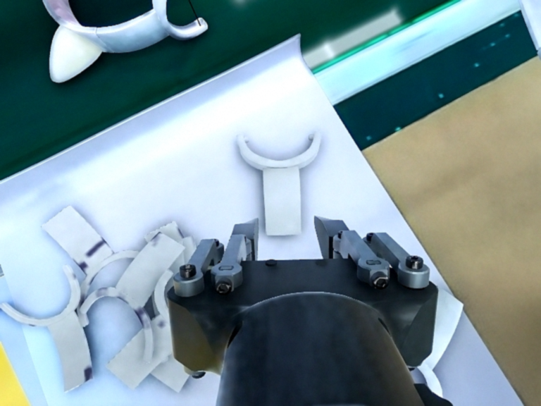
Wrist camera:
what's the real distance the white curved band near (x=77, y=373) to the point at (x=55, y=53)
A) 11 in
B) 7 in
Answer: A)
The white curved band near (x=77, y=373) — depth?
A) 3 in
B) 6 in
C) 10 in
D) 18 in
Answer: C)
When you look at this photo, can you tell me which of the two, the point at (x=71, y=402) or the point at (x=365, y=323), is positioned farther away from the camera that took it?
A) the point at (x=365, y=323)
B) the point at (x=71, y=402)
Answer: B)
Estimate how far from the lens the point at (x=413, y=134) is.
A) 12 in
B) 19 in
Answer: A)
